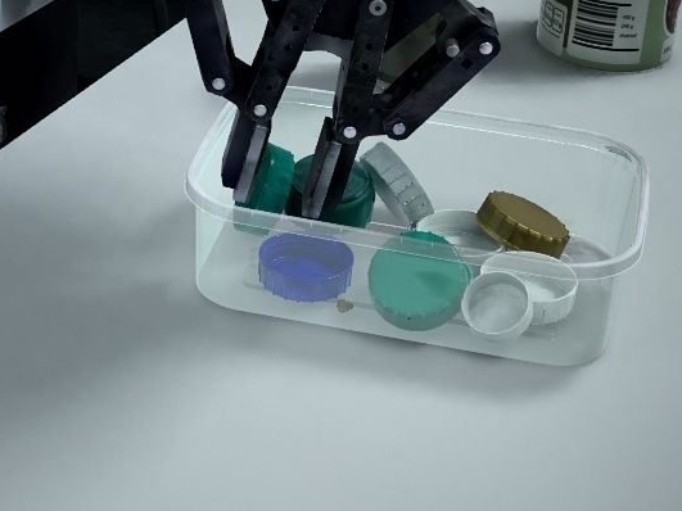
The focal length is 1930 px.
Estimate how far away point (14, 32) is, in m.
1.265
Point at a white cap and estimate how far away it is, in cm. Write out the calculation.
Location: (398, 176)
Edge pixels: (369, 150), (420, 218)
Apparent span = sqrt((420 - 369)^2 + (218 - 150)^2) = 85 px
True span: about 3.7 cm
Distance = focal length * true span / apparent span = 1930 * 3.7 / 85 = 84.0 cm
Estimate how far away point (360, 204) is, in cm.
82.5
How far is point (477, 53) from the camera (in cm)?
74.7
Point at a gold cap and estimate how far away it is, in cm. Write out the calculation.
Location: (516, 225)
Edge pixels: (481, 205), (564, 247)
Apparent span = sqrt((564 - 481)^2 + (247 - 205)^2) = 93 px
True span: about 3.9 cm
Distance = focal length * true span / apparent span = 1930 * 3.9 / 93 = 80.9 cm
